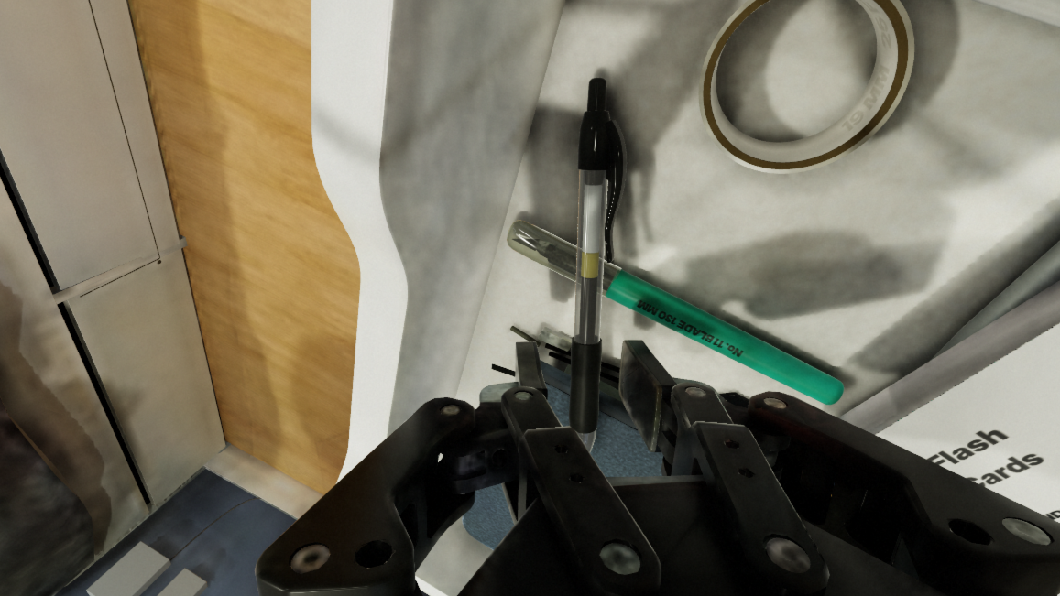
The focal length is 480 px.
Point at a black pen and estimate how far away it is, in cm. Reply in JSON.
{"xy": [584, 412], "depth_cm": 18.2}
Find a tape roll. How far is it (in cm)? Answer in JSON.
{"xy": [855, 134], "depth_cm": 11.8}
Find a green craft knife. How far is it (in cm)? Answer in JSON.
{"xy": [674, 311], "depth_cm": 17.4}
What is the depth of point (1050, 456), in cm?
12.5
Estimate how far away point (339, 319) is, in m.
1.041
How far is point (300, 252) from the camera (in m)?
0.979
